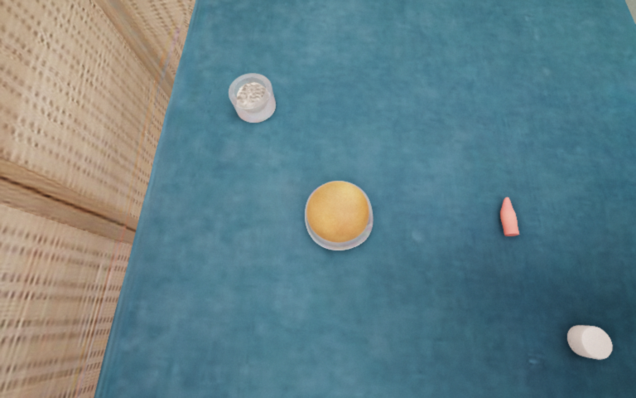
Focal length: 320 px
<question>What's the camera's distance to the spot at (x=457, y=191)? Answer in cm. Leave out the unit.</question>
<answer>41.8</answer>
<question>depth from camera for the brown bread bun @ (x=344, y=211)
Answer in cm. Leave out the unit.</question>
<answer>36.3</answer>
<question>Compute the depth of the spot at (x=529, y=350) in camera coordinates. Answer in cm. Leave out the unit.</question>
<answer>35.2</answer>
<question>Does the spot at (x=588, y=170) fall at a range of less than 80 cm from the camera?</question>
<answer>yes</answer>
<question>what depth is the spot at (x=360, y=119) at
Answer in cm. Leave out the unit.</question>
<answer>46.0</answer>
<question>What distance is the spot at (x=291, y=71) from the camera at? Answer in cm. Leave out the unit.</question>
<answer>49.5</answer>
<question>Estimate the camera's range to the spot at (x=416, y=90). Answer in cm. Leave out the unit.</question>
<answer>47.3</answer>
